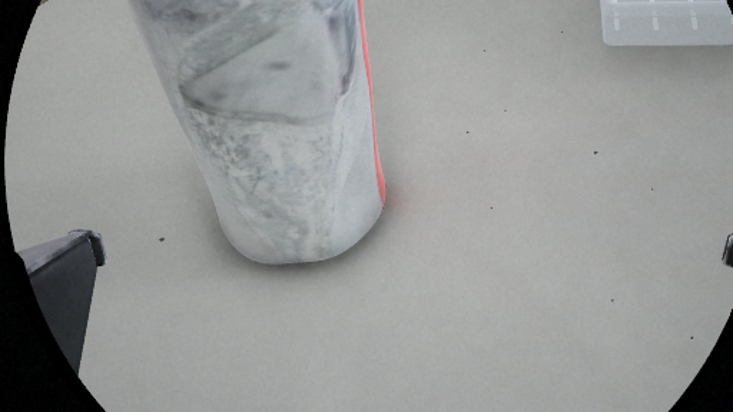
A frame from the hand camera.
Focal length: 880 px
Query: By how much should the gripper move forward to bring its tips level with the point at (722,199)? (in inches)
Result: 4.5 inches.
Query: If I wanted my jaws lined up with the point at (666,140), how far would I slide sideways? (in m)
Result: Right by 0.083 metres.
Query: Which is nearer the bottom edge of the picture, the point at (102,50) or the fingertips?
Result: The fingertips.
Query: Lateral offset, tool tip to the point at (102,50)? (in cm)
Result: Left by 10.6 centimetres.
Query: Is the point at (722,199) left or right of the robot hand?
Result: Right.
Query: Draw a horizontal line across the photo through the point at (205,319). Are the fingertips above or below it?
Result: Above.
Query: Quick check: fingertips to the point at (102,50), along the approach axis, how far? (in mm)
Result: 207 millimetres.
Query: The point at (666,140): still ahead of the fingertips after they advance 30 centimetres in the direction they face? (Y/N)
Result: N.
